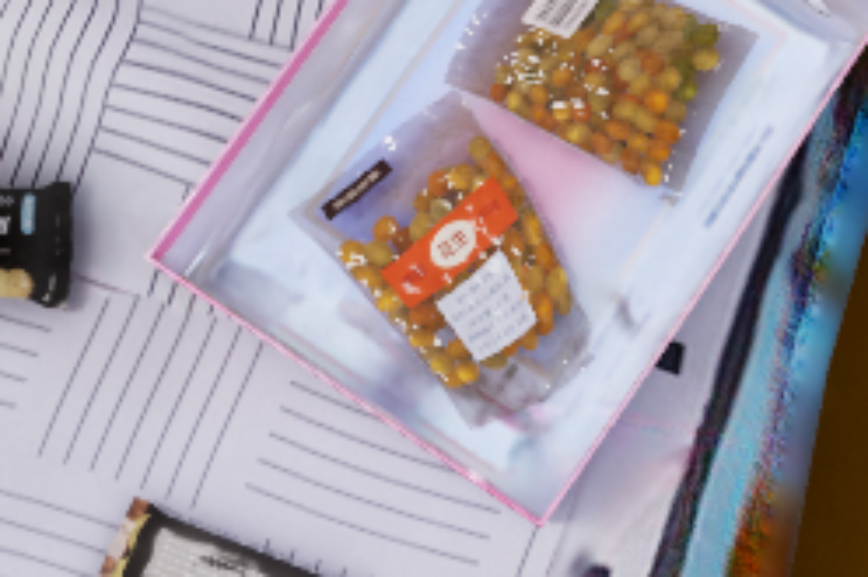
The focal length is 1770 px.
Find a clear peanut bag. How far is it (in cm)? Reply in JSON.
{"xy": [449, 236], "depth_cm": 83.3}
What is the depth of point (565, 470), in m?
0.845
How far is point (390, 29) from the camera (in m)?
0.873
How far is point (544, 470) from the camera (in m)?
0.844
